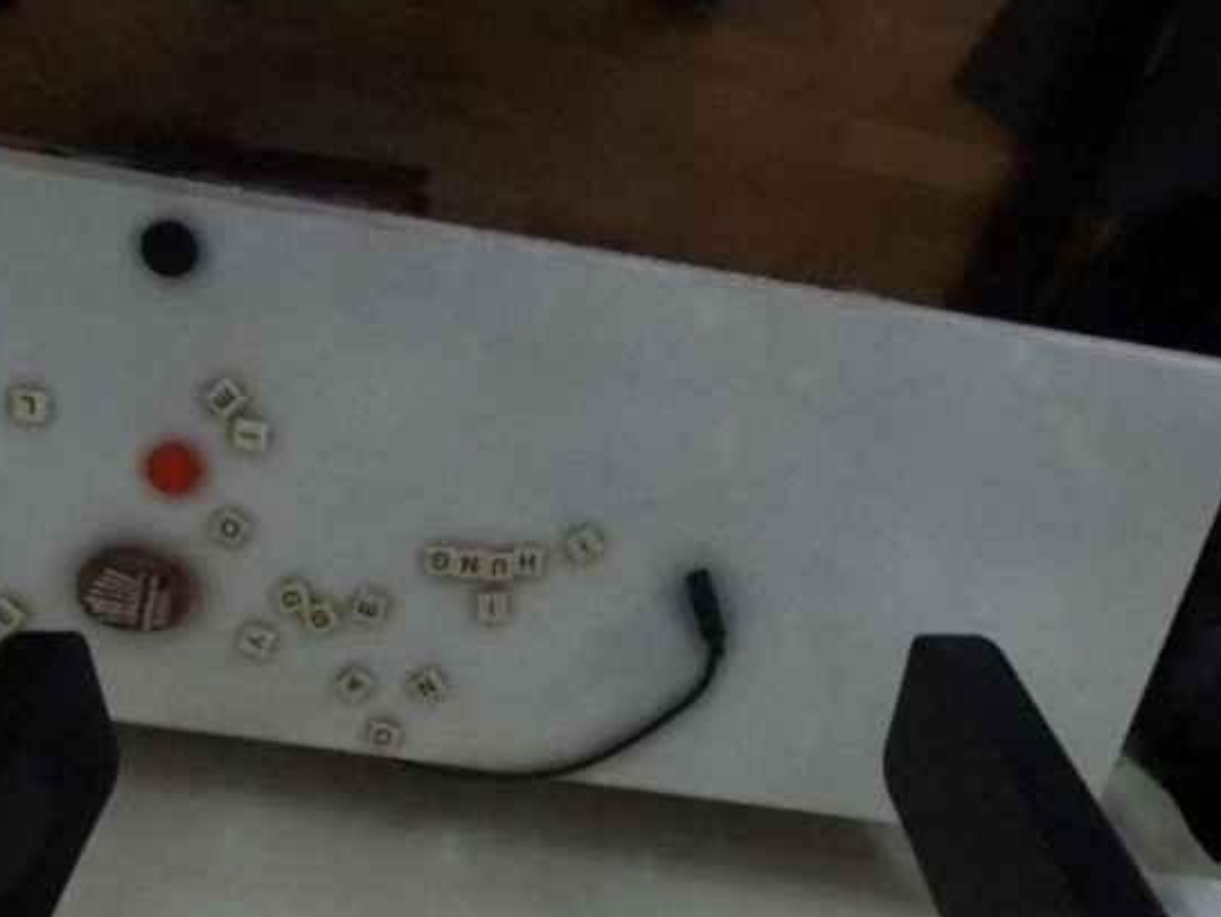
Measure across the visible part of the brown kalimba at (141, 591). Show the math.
Physical size ≈ 7.4 cm
Edges: (77, 575), (193, 604)
Size in the image = √((193 - 77)² + (604 - 575)²) = 120 px
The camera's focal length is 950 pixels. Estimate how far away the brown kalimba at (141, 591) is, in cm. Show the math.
Depth = focal length × physical size / size in the image = 950 × 7.4 / 120 = 58.6 cm
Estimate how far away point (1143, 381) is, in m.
0.599
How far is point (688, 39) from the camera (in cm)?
110.6
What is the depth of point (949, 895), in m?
0.090
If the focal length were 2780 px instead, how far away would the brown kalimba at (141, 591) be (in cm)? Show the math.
Depth = focal length × physical size / size in the image = 2780 × 7.4 / 120 = 171.4 cm
